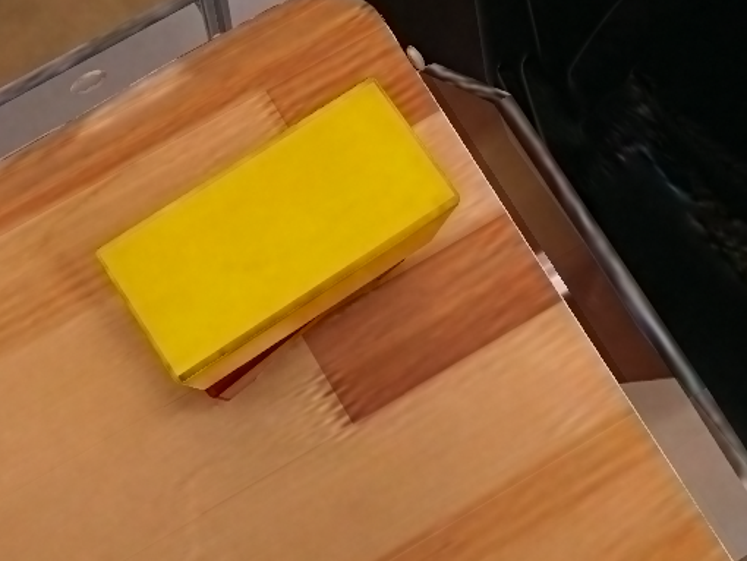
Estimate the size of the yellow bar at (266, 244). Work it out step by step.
Real size ≈ 6.0 cm
Endpoints: (139, 326), (424, 145)
Size in the image = √((424 - 139)² + (326 - 145)²) = 338 px
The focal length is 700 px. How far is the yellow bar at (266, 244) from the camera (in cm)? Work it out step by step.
Depth = focal length · real size / size in the image = 700 · 6.0 / 338 = 12.4 cm
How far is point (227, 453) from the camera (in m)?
0.18
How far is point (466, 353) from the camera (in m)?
0.18
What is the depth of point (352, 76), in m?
0.19
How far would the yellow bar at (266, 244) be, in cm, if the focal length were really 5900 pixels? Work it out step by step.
Depth = focal length · real size / size in the image = 5900 · 6.0 / 338 = 104.7 cm
